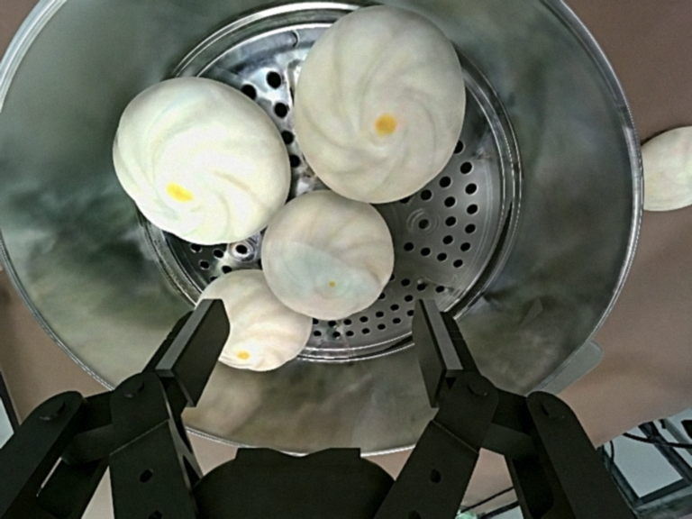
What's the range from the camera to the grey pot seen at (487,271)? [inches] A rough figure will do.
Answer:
8 inches
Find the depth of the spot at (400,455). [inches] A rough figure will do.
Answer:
24 inches
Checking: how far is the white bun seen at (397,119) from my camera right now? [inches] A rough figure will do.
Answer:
4 inches
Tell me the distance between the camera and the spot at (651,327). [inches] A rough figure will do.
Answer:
16 inches
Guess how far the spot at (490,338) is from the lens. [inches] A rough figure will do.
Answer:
7 inches
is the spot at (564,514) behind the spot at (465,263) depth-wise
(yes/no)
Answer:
no
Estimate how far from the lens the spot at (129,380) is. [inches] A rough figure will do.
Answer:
3 inches
